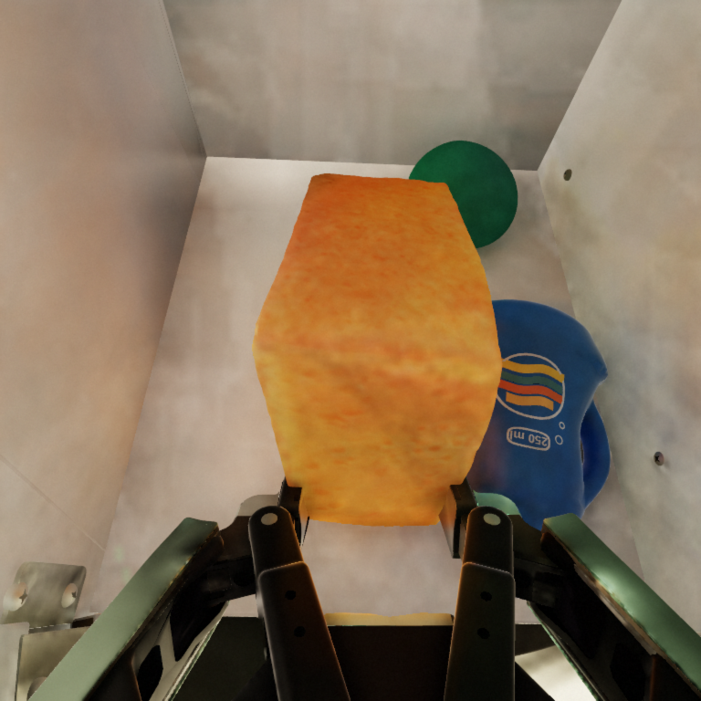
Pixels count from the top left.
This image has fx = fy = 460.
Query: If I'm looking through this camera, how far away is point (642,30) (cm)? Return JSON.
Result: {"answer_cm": 21.6}
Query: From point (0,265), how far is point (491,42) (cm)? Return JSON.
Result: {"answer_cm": 26.1}
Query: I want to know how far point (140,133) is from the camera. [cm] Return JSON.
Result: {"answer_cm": 21.7}
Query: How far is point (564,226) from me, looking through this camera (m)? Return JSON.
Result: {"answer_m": 0.284}
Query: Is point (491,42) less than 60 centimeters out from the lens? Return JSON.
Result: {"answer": true}
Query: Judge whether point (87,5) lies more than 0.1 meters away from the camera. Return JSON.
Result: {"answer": true}
